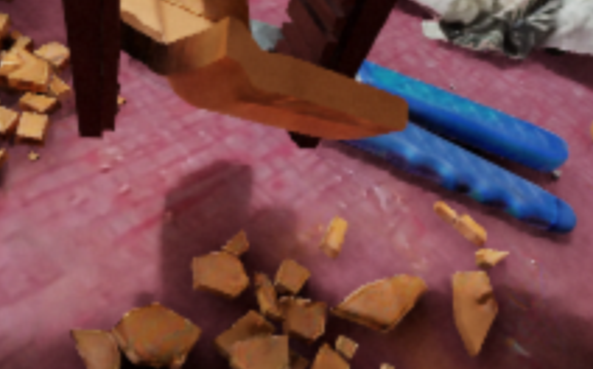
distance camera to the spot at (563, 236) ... 20 cm
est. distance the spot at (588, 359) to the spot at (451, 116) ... 11 cm
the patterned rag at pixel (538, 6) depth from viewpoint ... 32 cm
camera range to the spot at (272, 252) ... 15 cm
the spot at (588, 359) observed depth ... 16 cm
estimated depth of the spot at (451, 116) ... 21 cm
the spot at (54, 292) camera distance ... 11 cm
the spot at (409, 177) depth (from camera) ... 20 cm
